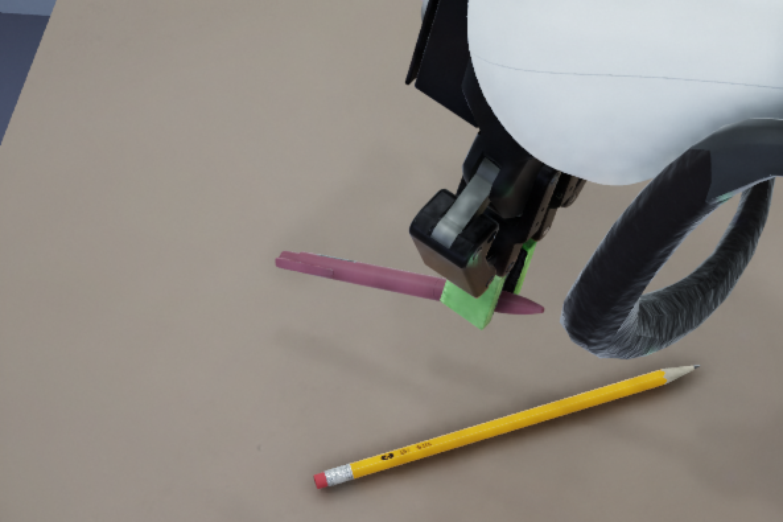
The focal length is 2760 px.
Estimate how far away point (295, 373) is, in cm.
127.9
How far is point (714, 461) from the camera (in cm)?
124.7
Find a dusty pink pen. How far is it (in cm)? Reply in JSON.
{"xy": [299, 261], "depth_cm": 121.5}
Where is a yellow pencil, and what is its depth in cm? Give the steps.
Location: (388, 461)
Edge pixels: (315, 482), (699, 366)
Apparent size = √((699 - 315)² + (482 - 366)²) = 401 px
Physical size ≈ 18.4 cm
Depth = focal length × physical size / apparent size = 2760 × 18.4 / 401 = 126.6 cm
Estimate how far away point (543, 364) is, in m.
1.276
